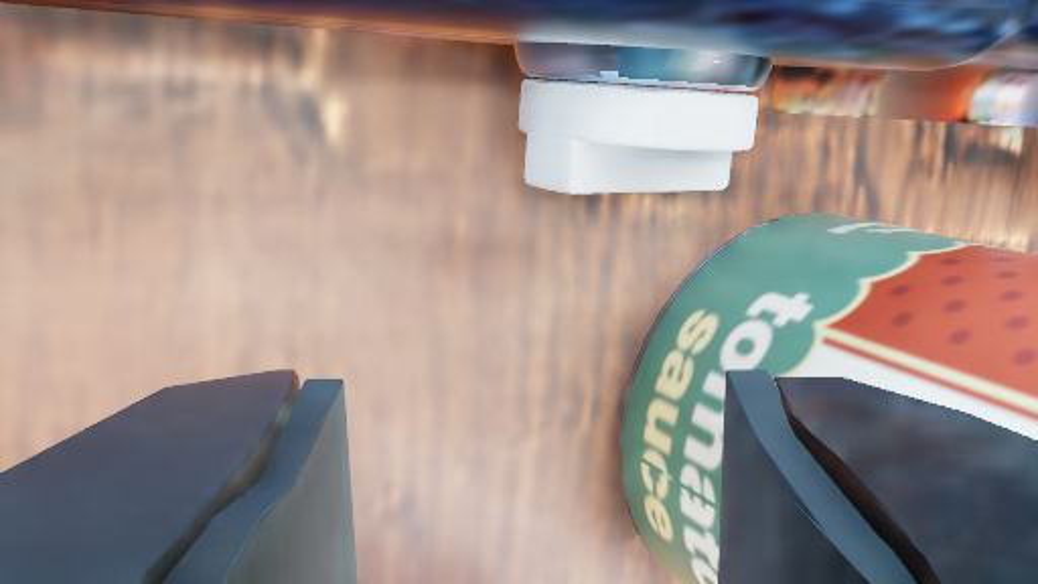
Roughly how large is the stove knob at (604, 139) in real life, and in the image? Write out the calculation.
Real size: about 2.4 cm
Edges: (527, 134), (744, 150)
Apparent size = sqrt((744 - 527)^2 + (150 - 134)^2) = 218 px
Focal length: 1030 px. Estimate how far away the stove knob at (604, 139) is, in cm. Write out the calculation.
Distance from the camera = focal length * real size / apparent size = 1030 * 2.4 / 218 = 11.3 cm
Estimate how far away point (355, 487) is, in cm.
13.6
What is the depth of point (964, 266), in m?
0.125
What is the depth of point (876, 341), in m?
0.120
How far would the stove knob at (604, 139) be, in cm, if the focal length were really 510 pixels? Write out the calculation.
Distance from the camera = focal length * real size / apparent size = 510 * 2.4 / 218 = 5.6 cm
